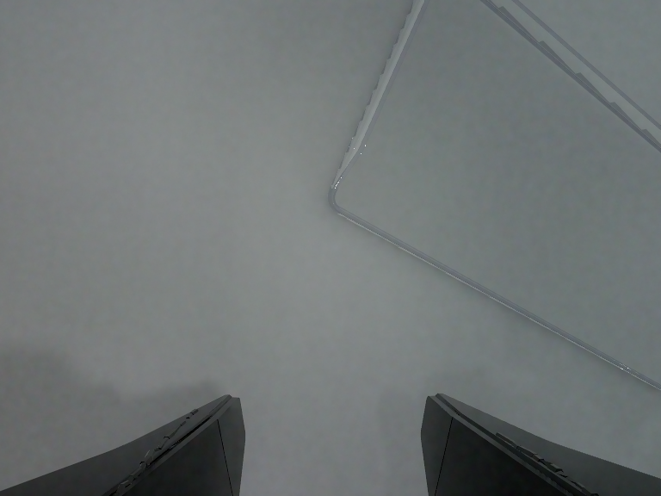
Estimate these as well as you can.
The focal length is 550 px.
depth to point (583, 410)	25.3 cm.
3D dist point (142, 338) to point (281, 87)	9.4 cm.
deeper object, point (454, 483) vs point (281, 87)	Point (281, 87).
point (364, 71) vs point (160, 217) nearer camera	Point (160, 217).
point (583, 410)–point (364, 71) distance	18.2 cm.
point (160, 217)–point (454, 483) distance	12.6 cm.
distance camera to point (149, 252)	17.0 cm.
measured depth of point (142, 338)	17.0 cm.
